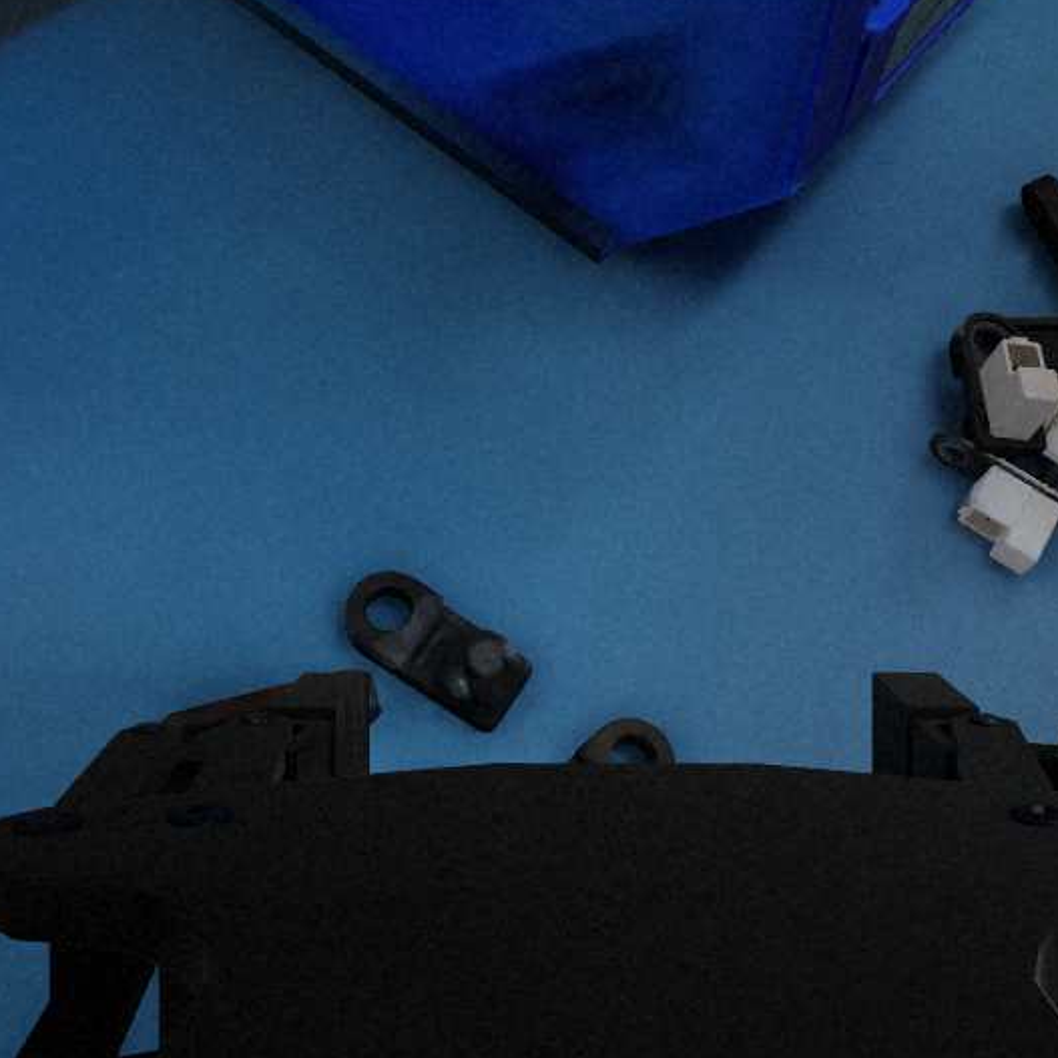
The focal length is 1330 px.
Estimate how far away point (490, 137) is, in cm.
40.0
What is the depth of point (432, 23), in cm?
38.2
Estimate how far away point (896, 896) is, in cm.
7.9
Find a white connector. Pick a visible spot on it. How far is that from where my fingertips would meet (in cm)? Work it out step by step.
Where the fingertips would meet: at (620, 748), depth ≈ 16.1 cm
White connector: at (1010, 406), depth ≈ 35.5 cm
Ahead = object depth - fingertip depth = 35.5 - 16.1 = 19.4 cm
Right of the fingertips ≈ 10.5 cm
Down from the fingertips ≈ -4.4 cm
Total distance = √(ahead² + right² + down²) = √(19.4² + 10.5² + (-4.4)²) = 22.5 cm
